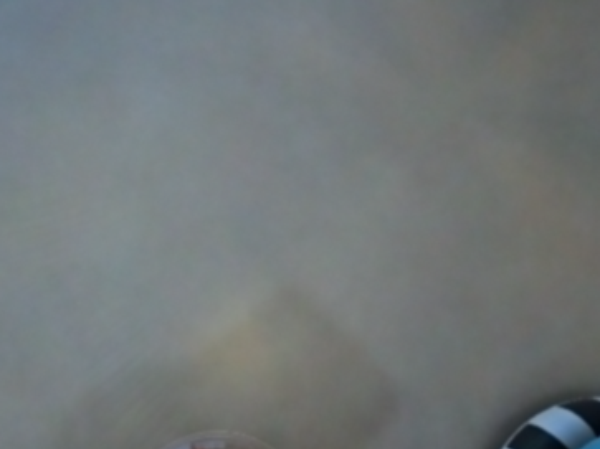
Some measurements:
In camera coordinates, the surface at [536, 309] has a depth of 21.5 centimeters.
The surface at [508, 233] lies at roughly 22.0 centimeters from the camera.
The distance separating the surface at [465, 360] and the surface at [508, 233] is roughly 6.2 centimeters.
